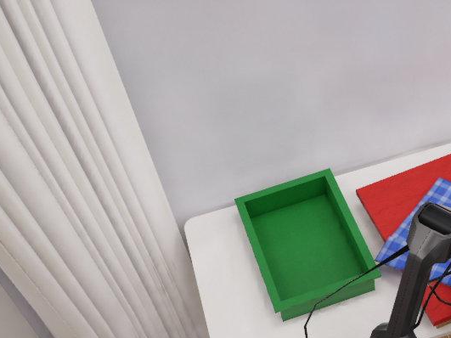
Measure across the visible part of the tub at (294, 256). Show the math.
True span ≈ 27.4 cm
Opposite edges: (256, 261), (356, 225)
Apparent span = √((356 - 256)² + (261 - 225)²) = 106 px
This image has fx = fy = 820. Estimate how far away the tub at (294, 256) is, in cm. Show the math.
Depth = focal length × true span / apparent span = 820 × 27.4 / 106 = 212.0 cm
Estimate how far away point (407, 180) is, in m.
2.187
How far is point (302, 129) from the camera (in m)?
2.175
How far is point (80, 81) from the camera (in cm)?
168.4
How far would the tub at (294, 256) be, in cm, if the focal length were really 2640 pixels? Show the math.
Depth = focal length × true span / apparent span = 2640 × 27.4 / 106 = 682.4 cm
